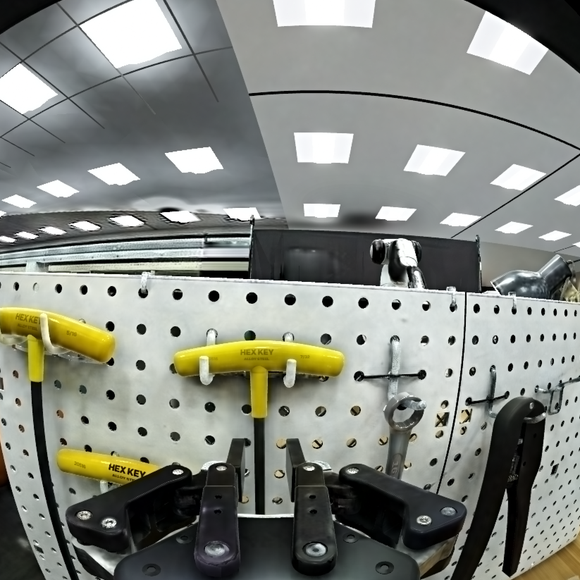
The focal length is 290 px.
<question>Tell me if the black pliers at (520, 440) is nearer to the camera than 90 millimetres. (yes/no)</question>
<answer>No</answer>
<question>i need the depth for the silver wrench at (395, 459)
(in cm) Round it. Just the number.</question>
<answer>16</answer>
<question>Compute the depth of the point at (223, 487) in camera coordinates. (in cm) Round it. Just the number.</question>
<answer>8</answer>
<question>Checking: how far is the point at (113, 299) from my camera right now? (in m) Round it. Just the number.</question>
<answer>0.18</answer>
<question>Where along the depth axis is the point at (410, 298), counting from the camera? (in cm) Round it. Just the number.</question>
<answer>20</answer>
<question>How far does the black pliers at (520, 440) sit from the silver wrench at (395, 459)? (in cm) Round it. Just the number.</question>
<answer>11</answer>
